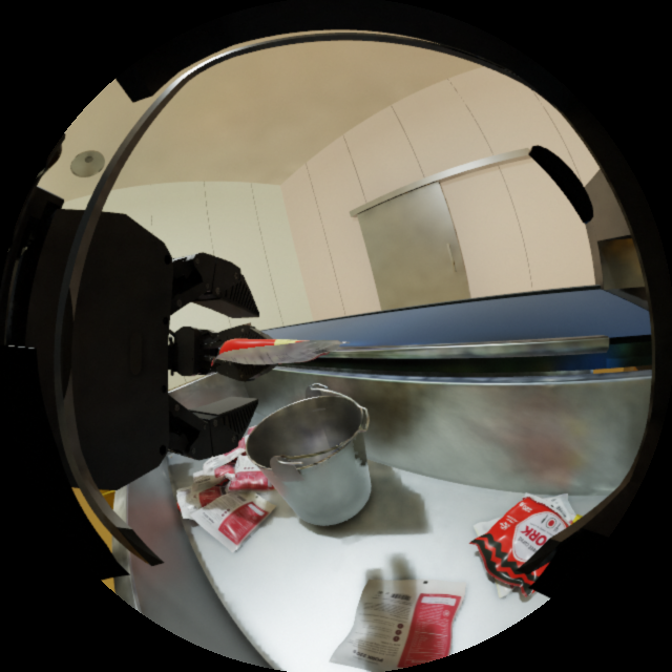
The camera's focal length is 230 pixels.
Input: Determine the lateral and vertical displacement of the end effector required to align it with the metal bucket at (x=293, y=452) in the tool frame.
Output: 3.5 centimetres left; 21.7 centimetres down
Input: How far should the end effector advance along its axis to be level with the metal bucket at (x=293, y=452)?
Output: approx. 30.4 centimetres
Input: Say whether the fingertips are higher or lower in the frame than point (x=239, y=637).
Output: higher
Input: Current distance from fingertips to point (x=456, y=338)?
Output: approx. 34.3 centimetres
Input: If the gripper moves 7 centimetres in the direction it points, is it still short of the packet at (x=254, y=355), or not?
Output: nope
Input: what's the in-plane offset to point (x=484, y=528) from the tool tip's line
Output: 31.4 centimetres right; 28.5 centimetres down
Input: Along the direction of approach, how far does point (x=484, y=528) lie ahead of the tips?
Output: approx. 7.4 centimetres
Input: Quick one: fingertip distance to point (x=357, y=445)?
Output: approx. 24.0 centimetres
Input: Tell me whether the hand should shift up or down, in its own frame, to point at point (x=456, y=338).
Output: up
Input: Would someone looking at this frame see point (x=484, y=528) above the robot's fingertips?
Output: nope
